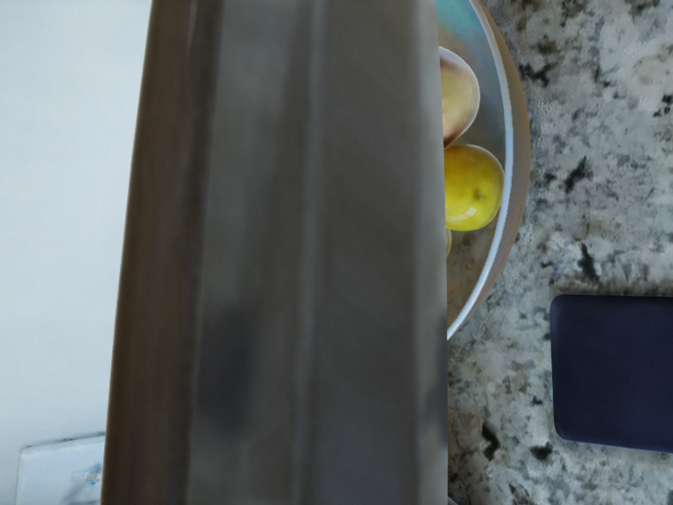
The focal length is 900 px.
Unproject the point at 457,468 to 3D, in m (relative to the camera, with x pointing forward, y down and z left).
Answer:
(0.679, 0.162, -0.091)

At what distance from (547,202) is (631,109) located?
8.5 centimetres

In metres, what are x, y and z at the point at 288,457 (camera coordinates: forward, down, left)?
(0.069, 0.016, 0.004)

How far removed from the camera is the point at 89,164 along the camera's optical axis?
0.697 meters

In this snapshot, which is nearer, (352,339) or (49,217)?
(352,339)

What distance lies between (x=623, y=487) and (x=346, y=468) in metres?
0.536

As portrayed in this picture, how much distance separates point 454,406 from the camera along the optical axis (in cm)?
68.0

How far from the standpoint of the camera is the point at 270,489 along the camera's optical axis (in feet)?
0.209

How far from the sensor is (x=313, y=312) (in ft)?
0.248

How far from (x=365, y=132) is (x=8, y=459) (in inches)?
29.21

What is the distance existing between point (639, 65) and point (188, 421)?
550 millimetres

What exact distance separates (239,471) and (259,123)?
0.024m

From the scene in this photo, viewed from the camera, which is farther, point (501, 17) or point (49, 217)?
point (49, 217)

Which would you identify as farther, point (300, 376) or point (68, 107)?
point (68, 107)

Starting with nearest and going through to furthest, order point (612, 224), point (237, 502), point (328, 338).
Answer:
1. point (237, 502)
2. point (328, 338)
3. point (612, 224)

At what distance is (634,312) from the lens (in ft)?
1.802

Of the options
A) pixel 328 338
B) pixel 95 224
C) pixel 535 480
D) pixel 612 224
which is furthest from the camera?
pixel 95 224

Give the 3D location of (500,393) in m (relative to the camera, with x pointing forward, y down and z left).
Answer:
(0.643, 0.100, -0.117)

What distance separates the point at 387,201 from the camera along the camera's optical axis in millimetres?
87

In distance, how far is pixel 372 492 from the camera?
7.8 cm

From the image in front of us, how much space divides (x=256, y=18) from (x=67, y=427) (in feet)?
2.506

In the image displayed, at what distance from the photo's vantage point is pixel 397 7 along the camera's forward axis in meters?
0.103

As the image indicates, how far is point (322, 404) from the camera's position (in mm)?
75
